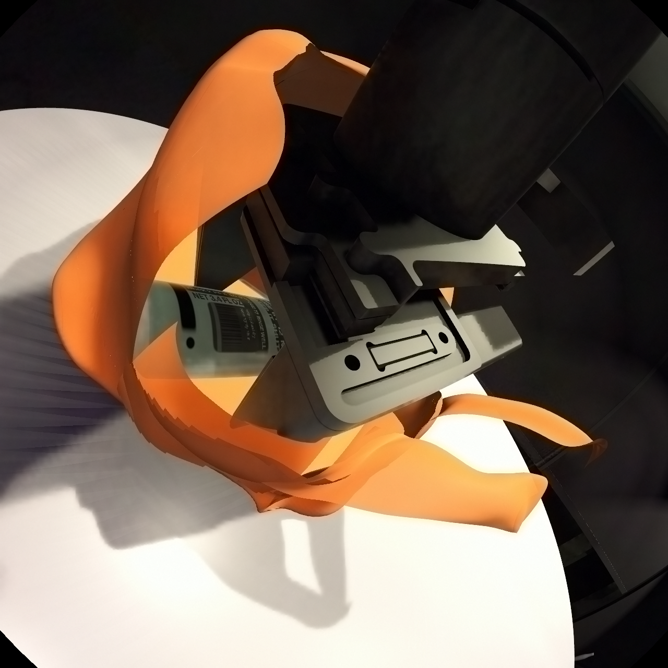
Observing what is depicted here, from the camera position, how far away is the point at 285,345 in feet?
0.200

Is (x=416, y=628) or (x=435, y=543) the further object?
(x=435, y=543)

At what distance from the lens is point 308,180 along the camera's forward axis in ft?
0.217

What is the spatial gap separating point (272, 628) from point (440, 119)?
15.4 cm

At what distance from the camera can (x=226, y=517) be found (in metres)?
0.094

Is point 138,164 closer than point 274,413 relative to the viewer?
No

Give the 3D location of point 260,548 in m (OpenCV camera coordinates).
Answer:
(-0.027, 0.080, 0.093)

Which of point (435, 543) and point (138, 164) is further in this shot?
point (138, 164)

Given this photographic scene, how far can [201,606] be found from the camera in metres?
0.063

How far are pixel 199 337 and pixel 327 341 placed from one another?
0.067 meters

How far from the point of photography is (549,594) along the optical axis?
21.1 cm

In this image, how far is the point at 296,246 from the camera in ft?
0.198

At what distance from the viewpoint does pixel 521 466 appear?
46.2 cm

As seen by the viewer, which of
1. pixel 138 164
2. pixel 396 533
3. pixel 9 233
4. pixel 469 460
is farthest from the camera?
pixel 469 460

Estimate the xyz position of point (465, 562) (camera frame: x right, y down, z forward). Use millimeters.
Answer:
(96, 166, 166)

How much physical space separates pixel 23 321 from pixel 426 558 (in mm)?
234

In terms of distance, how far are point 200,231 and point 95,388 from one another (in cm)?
7.6

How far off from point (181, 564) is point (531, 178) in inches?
5.86

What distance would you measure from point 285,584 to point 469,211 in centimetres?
13.5

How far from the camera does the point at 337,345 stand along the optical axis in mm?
59

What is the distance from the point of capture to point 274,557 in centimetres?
9.4

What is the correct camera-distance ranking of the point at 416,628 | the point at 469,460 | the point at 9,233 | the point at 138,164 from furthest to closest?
the point at 469,460
the point at 138,164
the point at 416,628
the point at 9,233

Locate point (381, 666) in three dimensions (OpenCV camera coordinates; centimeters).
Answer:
(2.0, 14.4, 7.5)
